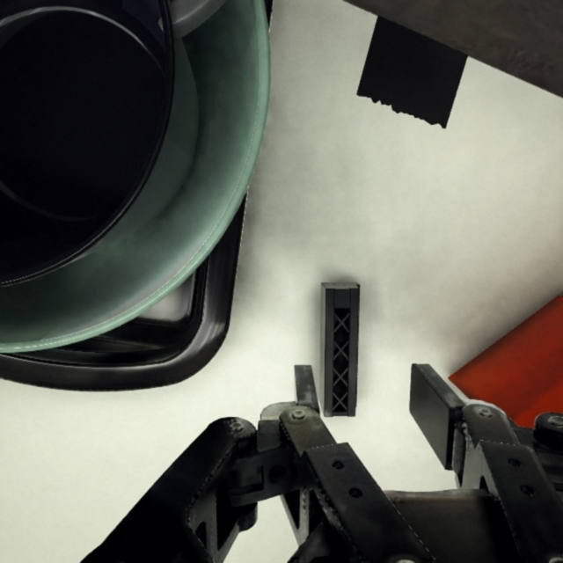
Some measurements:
Would you say the surface at (76, 412) or the surface at (171, 183) is farther from the camera? Reply in plain English.
Answer:
The surface at (76, 412) is more distant.
The surface at (350, 314) — depth? Reply in plain English.
Answer:
19.7 cm.
Please tell me the depth of the surface at (40, 128) as seen from the camera. Reply in plain English.
Answer:
The surface at (40, 128) sits about 17.6 cm away.
What is the distance between the camera and the surface at (418, 375)? Reply in plain English.
Answer:
That's 15.8 cm.
